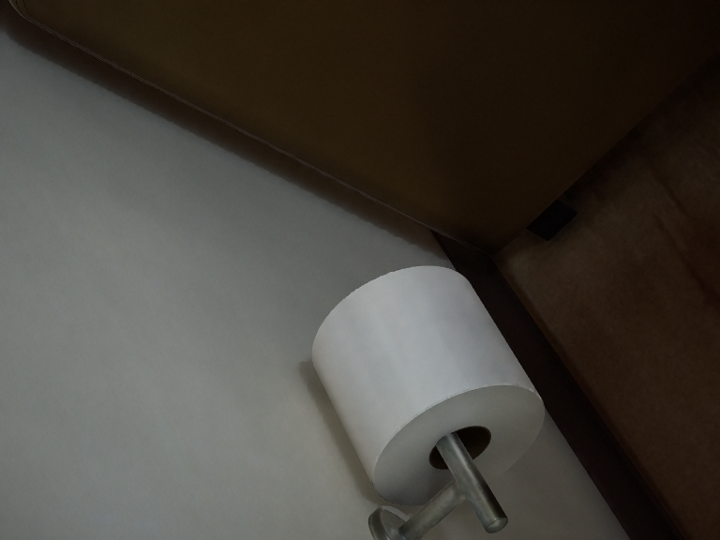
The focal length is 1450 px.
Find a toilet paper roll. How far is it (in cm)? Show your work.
Position in the image: (376, 368)
Opposite edges: (343, 424), (507, 342)
Apparent size = √((507 - 343)² + (424 - 342)²) = 183 px
Real size ≈ 11.4 cm
Depth = focal length × real size / apparent size = 1450 × 11.4 / 183 = 90.3 cm
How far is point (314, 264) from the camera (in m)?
1.151
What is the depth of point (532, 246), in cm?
150.3
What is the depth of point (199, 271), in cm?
97.9
